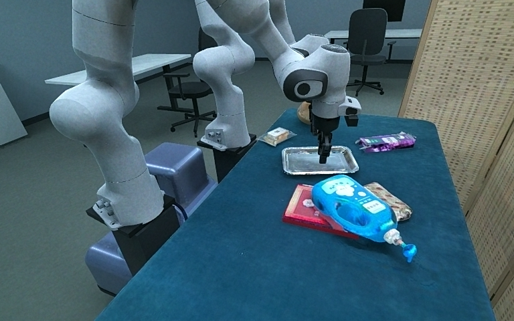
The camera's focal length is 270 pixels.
How long is the blue detergent bottle at (345, 202) (mm)? Answer: 212
How much distance separates the camera from the purple carton (mm)? Answer: 1049
Which is farther away in this picture, the blue detergent bottle at (345, 202) or the bagged bread? Answer: bagged bread
